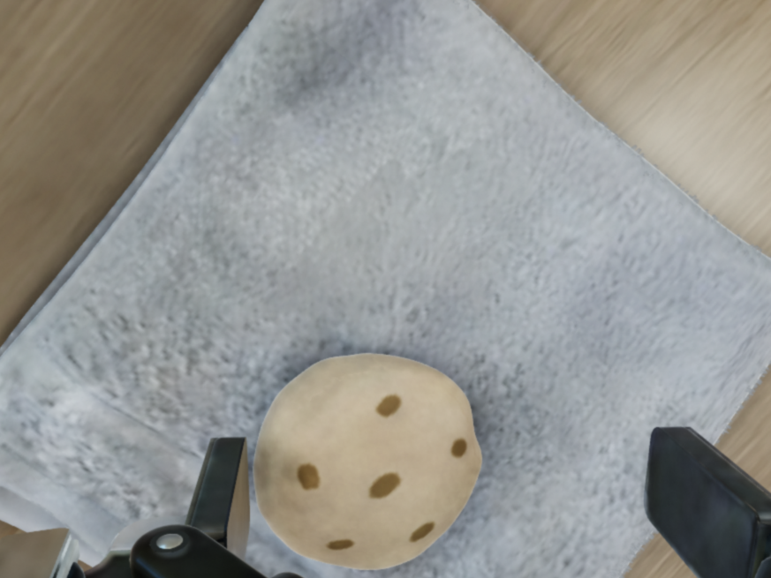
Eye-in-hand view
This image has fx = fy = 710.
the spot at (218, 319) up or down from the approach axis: up
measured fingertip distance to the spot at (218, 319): 0.060 m
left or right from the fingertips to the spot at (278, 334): left
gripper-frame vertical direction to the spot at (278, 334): up
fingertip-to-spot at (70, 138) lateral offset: 0.094 m left
